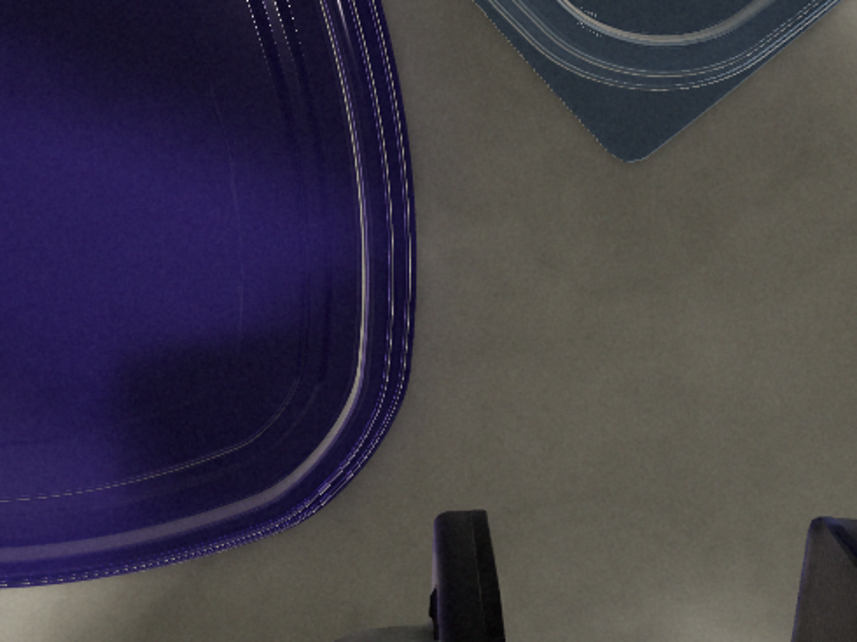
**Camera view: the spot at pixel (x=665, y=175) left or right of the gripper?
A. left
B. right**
B. right

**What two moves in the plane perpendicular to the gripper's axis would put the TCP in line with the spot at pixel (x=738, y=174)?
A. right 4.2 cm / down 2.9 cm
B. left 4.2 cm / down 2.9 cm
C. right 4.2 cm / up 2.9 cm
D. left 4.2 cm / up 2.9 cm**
C. right 4.2 cm / up 2.9 cm

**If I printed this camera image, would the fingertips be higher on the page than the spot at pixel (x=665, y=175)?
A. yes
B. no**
B. no

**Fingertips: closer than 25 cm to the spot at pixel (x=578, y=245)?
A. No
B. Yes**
B. Yes

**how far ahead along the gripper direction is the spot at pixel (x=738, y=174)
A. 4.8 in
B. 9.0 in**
A. 4.8 in

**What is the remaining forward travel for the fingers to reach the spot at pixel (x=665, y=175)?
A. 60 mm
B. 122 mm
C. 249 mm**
B. 122 mm

